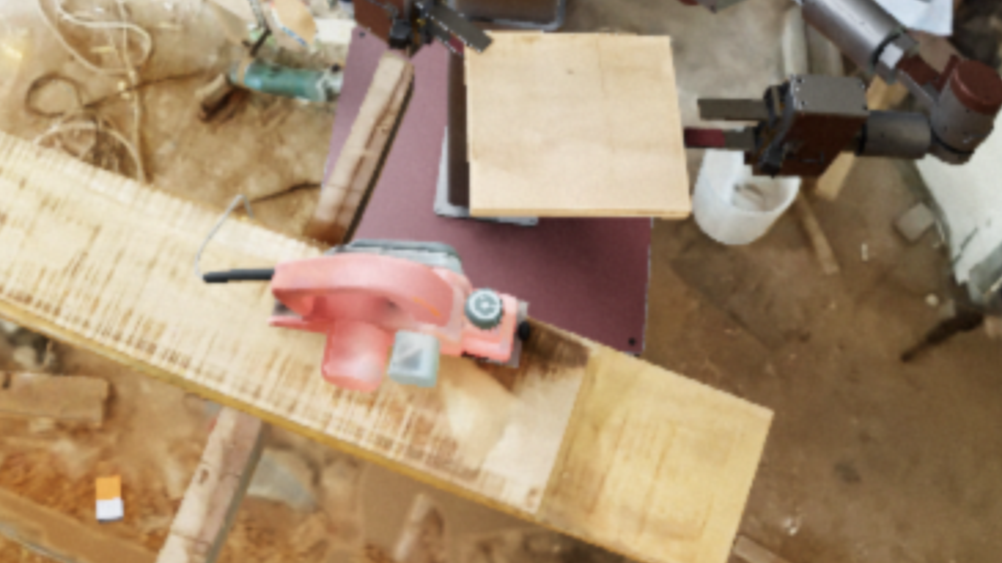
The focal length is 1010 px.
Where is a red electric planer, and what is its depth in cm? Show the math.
Pixel: (350, 300)
Endpoints: (360, 239), (373, 389)
Span in the image = sqrt((373 - 360)^2 + (389 - 239)^2) = 151 px
Actual span ≈ 16.2 cm
Distance = focal length * actual span / span in the image = 1010 * 16.2 / 151 = 108.4 cm
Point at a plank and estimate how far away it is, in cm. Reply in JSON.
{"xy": [619, 487], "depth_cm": 105.2}
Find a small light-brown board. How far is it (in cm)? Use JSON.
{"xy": [542, 138], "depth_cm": 97.9}
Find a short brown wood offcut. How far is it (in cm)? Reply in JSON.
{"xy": [9, 388], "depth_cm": 197.6}
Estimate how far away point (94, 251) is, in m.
1.14
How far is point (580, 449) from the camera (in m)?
1.06
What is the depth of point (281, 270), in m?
1.00
